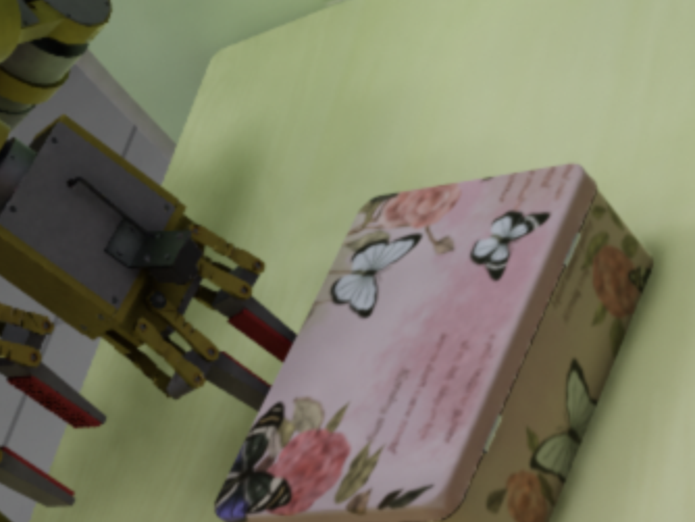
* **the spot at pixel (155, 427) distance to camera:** 1.74 metres
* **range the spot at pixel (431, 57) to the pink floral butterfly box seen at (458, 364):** 0.46 metres
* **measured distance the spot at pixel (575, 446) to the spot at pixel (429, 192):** 0.20 metres
